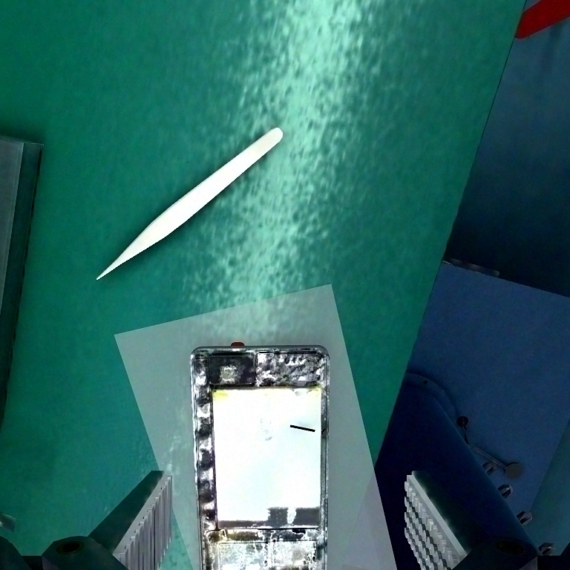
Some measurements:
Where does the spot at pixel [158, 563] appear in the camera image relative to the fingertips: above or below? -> Below.
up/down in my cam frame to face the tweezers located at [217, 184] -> Up.
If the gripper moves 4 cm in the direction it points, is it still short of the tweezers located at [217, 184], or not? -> Yes.
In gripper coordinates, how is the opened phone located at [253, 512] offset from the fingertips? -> 1.9 cm to the left, 5.5 cm down, 11.1 cm forward.
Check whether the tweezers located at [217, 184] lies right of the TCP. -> No.
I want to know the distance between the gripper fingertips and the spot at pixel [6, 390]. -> 18.7 cm.
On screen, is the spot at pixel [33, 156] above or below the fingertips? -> Above.
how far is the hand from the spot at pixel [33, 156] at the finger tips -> 19.7 cm.
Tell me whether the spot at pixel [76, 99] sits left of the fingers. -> Yes.
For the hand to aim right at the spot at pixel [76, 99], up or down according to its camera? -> Up.
